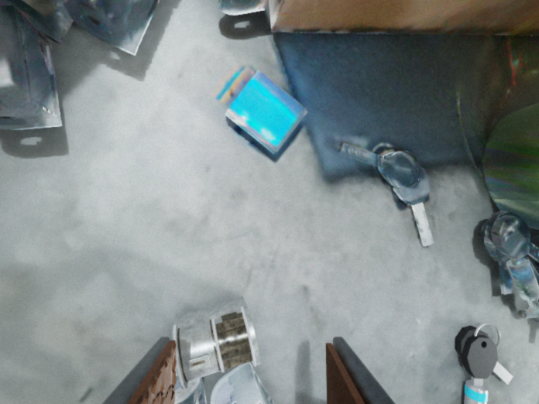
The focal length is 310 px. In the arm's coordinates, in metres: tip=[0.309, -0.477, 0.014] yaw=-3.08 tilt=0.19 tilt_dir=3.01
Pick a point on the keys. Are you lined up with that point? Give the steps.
Keys: at (412, 182)
Where the gripper would land: (237, 328)
Error right in the picture ≈ 0.106 m
Error up in the picture ≈ 0.073 m
Picture right, in the arm's axes = (cos(yaw), sin(yaw)) = (cos(-3.08), sin(-3.08)) = (-0.998, -0.062)
Picture up, in the arm's axes = (-sin(yaw), cos(yaw)) = (0.062, -0.998)
Move = error right × picture right + error up × picture up = 0.106 × (-0.998, -0.062) + 0.073 × (0.062, -0.998) = (-0.101, -0.079) m
Target = tip + move = (0.309, -0.477) + (-0.101, -0.079) = (0.208, -0.556) m
Distance to move = √((-0.101)² + (-0.079)²) = 0.128 m
Lined up (within 0.02 m)? 0.128 ≥ 0.02, so no
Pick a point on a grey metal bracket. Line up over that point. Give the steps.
Grey metal bracket: at (0, 35)
Where the gripper would land: (237, 328)
Error right in the picture ≈ -0.098 m
Error up in the picture ≈ 0.128 m
Picture right, in the arm's axes = (cos(yaw), sin(yaw)) = (cos(-3.08), sin(-3.08)) = (-0.998, -0.062)
Picture up, in the arm's axes = (-sin(yaw), cos(yaw)) = (0.062, -0.998)
Move = error right × picture right + error up × picture up = -0.098 × (-0.998, -0.062) + 0.128 × (0.062, -0.998) = (0.106, -0.122) m
Target = tip + move = (0.309, -0.477) + (0.106, -0.122) = (0.415, -0.599) m
Distance to move = √(0.106² + (-0.122)²) = 0.162 m
Lined up to begin with (within 0.02 m)? 0.162 ≥ 0.02, so no
